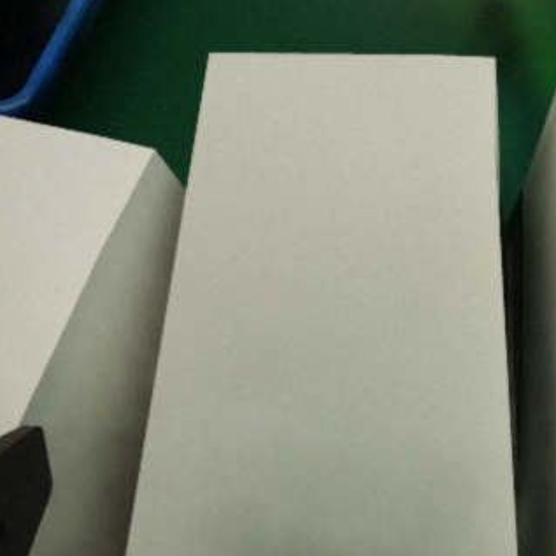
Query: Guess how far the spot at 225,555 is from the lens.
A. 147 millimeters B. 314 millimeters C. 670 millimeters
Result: A. 147 millimeters
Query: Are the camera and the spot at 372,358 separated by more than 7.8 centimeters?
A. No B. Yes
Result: B. Yes
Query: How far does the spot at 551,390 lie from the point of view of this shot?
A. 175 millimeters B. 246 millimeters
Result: A. 175 millimeters
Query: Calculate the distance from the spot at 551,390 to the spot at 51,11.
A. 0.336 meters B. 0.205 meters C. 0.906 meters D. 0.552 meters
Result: D. 0.552 meters
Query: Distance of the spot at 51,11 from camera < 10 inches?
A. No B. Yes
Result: A. No
